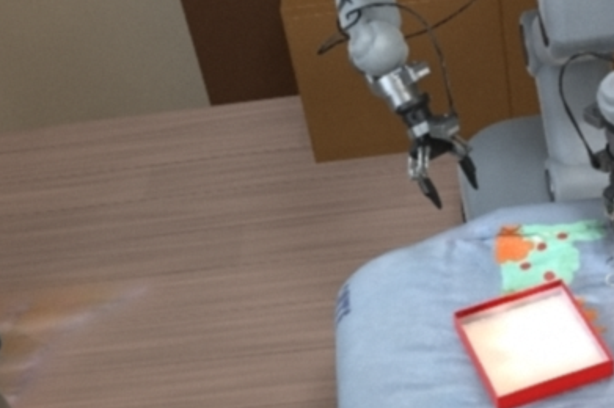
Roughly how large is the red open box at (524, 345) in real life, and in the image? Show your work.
True size ≈ 21.1 cm
Edges: (473, 363), (591, 324)
Size in the image = sqrt((591 - 473)^2 + (363 - 324)^2) = 124 px
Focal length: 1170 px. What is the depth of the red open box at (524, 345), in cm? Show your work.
Distance from the camera = focal length * true size / size in the image = 1170 * 21.1 / 124 = 199.1 cm
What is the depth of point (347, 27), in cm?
206.4
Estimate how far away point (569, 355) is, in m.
1.960
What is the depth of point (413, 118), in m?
2.029
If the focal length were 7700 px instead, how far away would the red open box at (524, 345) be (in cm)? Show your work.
Distance from the camera = focal length * true size / size in the image = 7700 * 21.1 / 124 = 1310.2 cm
